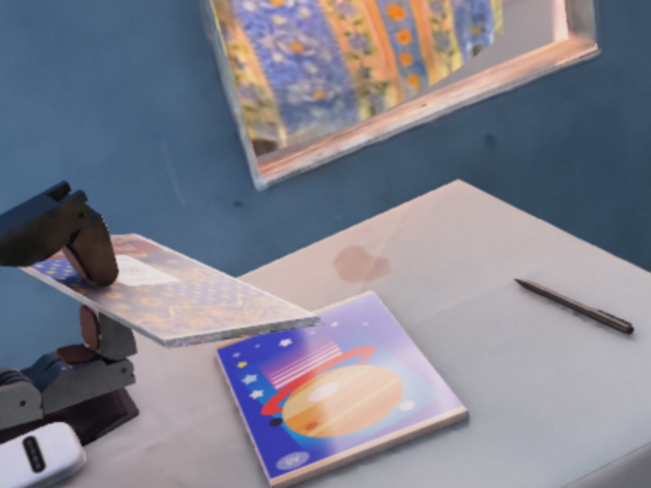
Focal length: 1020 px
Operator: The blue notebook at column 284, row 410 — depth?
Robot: 85 cm
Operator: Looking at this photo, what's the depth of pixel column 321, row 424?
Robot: 82 cm
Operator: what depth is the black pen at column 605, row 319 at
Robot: 86 cm
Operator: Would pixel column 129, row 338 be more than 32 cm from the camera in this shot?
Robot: yes
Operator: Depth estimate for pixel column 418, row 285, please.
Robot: 99 cm
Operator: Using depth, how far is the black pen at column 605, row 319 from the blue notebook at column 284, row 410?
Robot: 28 cm
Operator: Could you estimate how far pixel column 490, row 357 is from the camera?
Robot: 86 cm
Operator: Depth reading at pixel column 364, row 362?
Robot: 88 cm
